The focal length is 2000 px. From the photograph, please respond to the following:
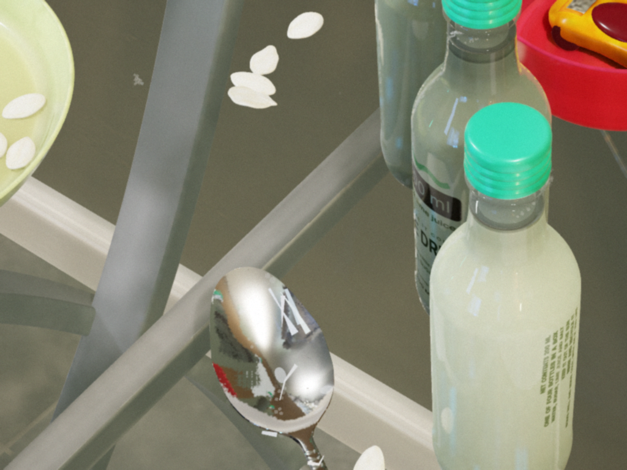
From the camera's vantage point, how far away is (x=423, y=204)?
70.2 centimetres

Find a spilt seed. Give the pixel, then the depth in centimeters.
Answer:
[310, 20], 86.1 centimeters

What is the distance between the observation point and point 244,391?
2.391ft

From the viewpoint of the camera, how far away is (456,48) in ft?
2.140

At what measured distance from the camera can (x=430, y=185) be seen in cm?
68.9

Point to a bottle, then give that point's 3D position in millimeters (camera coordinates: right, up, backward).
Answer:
[480,302], at (52, -21, -618)

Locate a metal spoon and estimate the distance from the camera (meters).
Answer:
(289, 388), 0.734 meters

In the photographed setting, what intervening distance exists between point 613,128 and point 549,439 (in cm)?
17.8

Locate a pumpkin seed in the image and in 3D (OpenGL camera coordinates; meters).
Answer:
(21,158), at (-0.119, 0.031, -0.812)

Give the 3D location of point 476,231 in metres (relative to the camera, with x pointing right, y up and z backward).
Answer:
(0.050, 0.001, -0.609)

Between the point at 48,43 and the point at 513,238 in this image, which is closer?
the point at 513,238

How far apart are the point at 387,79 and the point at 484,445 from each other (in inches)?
6.30

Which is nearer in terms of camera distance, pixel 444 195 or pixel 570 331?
pixel 570 331

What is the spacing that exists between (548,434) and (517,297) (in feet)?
0.236

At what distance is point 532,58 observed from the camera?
2.572 ft

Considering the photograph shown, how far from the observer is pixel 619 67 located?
83.2 centimetres

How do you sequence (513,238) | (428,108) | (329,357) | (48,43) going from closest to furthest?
(513,238) < (428,108) < (329,357) < (48,43)

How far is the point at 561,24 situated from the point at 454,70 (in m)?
0.183

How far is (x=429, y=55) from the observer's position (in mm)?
732

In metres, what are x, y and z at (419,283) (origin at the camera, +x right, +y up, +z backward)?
(0.039, -0.018, -0.741)

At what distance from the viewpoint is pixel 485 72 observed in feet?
2.147
